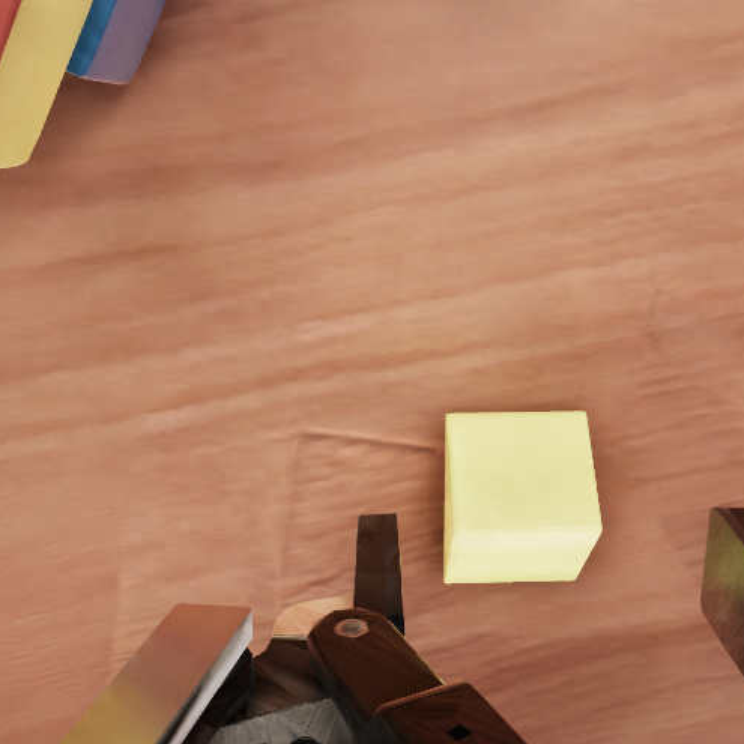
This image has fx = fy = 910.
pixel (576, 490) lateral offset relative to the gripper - right 0.8 cm
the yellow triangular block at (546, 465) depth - 18.7 cm
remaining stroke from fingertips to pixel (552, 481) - 1.6 cm
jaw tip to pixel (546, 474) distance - 1.9 cm
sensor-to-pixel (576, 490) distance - 18.5 cm
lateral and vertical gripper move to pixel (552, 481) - right 0.4 cm, up 0.7 cm
